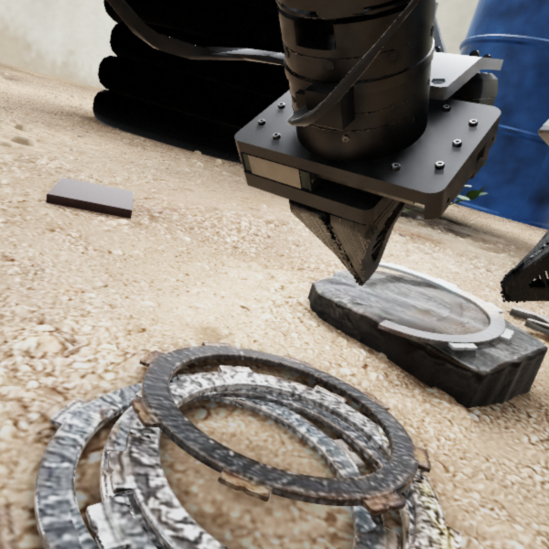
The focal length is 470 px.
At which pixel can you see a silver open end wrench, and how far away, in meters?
(540, 323), 0.418 meters

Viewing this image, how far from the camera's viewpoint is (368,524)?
157mm

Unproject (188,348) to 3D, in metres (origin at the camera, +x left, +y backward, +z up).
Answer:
(0.041, -0.225, -0.035)

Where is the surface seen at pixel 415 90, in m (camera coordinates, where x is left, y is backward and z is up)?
(-0.053, -0.178, 0.069)

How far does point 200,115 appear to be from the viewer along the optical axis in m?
1.050

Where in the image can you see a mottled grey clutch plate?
(51,522)

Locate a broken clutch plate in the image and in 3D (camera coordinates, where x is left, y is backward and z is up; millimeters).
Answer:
(486, 307), at (-147, -329, -23)

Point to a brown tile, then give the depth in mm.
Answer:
[88,198], 423 mm

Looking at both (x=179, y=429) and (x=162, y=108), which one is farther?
(x=162, y=108)

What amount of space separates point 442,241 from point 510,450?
58.5cm

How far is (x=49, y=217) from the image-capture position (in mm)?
374

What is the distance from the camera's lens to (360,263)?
0.807 feet

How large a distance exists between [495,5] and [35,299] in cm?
196.2

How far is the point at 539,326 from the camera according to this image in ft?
1.370

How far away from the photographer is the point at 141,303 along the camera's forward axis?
10.76 inches

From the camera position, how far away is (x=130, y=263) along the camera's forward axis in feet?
1.093

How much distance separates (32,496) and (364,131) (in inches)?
6.46

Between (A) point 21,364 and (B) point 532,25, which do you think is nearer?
(A) point 21,364

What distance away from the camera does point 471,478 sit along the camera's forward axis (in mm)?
208

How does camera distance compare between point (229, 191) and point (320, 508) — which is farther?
point (229, 191)

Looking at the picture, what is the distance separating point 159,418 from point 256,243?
0.310 m
